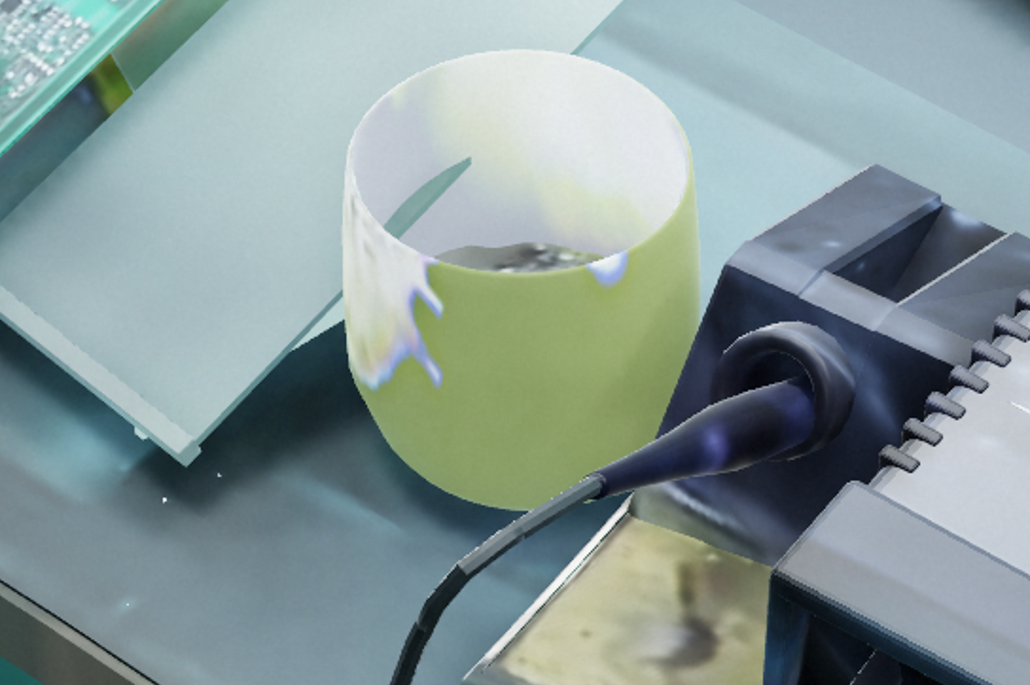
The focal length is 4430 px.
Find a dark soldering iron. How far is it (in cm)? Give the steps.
Location: (728, 434)
Edge pixels: (691, 416), (715, 474)
Size in pixels = sqrt((715 - 691)^2 + (474 - 416)^2) = 63 px
Physical size: about 1.6 cm
Depth = focal length * physical size / size in pixels = 4430 * 1.6 / 63 = 112.5 cm
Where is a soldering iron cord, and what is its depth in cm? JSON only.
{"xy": [417, 644], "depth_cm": 105.8}
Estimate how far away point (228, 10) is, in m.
1.319
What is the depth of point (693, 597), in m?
1.187
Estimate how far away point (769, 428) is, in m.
1.139
